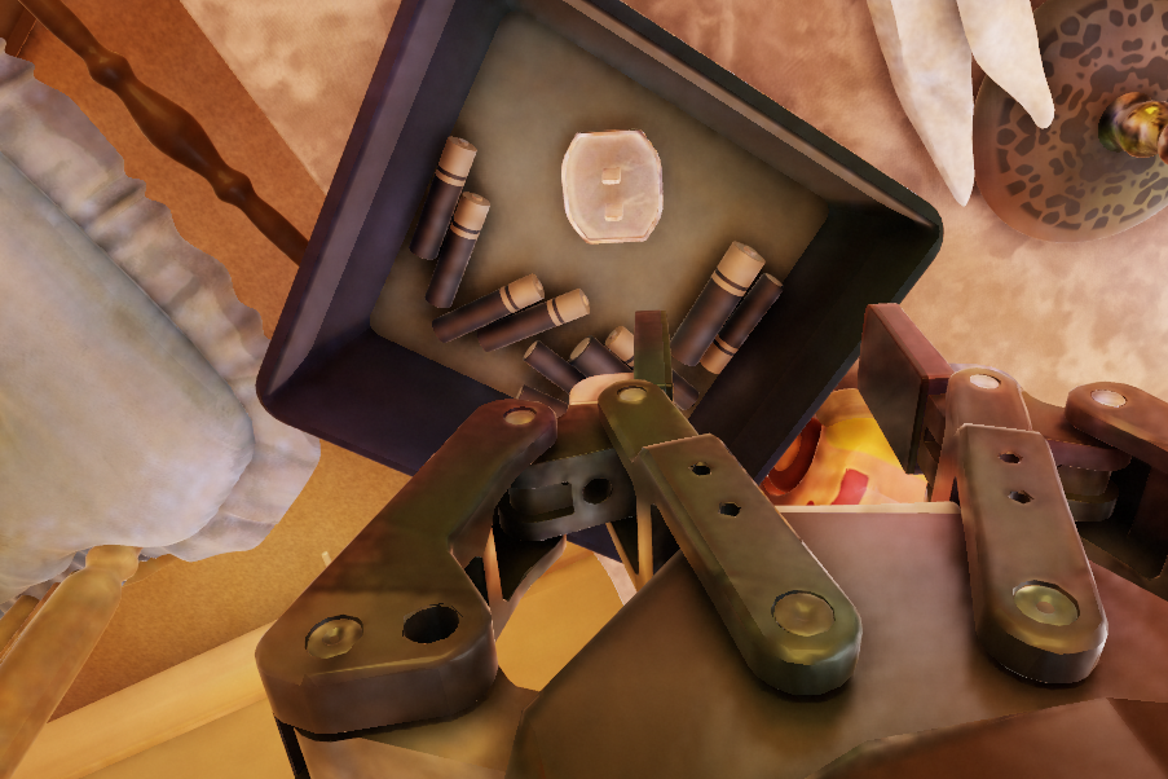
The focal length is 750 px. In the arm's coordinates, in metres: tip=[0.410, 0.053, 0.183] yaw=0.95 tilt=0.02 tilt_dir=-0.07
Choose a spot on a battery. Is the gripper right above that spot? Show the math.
Battery: at (467, 228)
Spot straight below the gripper: (709, 204)
Error right in the picture: about -0.086 m
Error up in the picture: about -0.005 m
Picture right, in the arm's axes = (cos(yaw), sin(yaw)) = (cos(0.95), sin(0.95)) = (0.582, 0.813)
Picture up, in the arm's axes = (-sin(yaw), cos(yaw)) = (-0.813, 0.582)
Move = error right * picture right + error up * picture up = -0.086 * (0.582, 0.813) + (-0.005) * (-0.813, 0.582) = (-0.046, -0.073) m
New position = tip + move = (0.410, 0.053) + (-0.046, -0.073) = (0.364, -0.020) m
Length of the move = sqrt((-0.046)^2 + (-0.073)^2) = 0.086 m
Lined up (within 0.02 m)? 0.086 >= 0.02, so no
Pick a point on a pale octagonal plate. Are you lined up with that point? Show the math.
Pale octagonal plate: at (621, 184)
Spot straight below the gripper: (709, 204)
Error right in the picture: about -0.032 m
Error up in the picture: about 0.008 m
Picture right, in the arm's axes = (cos(yaw), sin(yaw)) = (cos(0.95), sin(0.95)) = (0.582, 0.813)
Picture up, in the arm's axes = (-sin(yaw), cos(yaw)) = (-0.813, 0.582)
Move = error right * picture right + error up * picture up = -0.032 * (0.582, 0.813) + 0.008 * (-0.813, 0.582) = (-0.025, -0.021) m
New position = tip + move = (0.410, 0.053) + (-0.025, -0.021) = (0.385, 0.032) m
Length of the move = sqrt((-0.025)^2 + (-0.021)^2) = 0.033 m
Lined up (within 0.02 m)? 0.033 >= 0.02, so no
